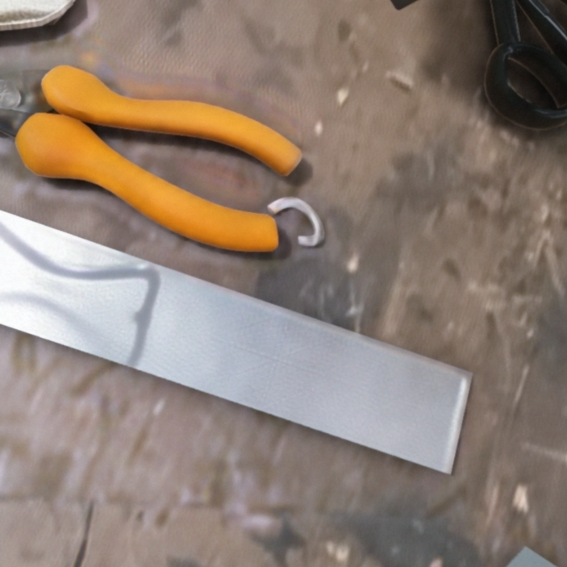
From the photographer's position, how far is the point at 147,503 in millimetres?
297

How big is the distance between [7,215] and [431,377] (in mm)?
195

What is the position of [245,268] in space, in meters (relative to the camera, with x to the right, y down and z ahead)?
(-0.017, -0.007, 0.327)

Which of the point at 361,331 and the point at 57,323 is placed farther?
the point at 361,331

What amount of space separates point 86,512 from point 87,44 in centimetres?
20.7

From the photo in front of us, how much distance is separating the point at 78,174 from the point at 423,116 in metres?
0.170

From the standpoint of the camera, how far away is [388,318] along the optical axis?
0.336 meters

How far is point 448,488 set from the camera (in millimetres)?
324

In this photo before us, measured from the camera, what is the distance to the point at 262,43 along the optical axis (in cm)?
35.5

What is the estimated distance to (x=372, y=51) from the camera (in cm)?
36.7

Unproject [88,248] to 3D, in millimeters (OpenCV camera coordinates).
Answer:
(-83, -15, 309)

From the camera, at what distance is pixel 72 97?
0.304 m

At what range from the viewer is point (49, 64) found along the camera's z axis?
1.085 ft

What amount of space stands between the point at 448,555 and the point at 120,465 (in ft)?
0.463

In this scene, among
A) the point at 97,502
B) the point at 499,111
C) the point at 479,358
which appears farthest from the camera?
the point at 499,111

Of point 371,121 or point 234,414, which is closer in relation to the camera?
point 234,414

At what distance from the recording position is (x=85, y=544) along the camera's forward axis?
0.947 feet
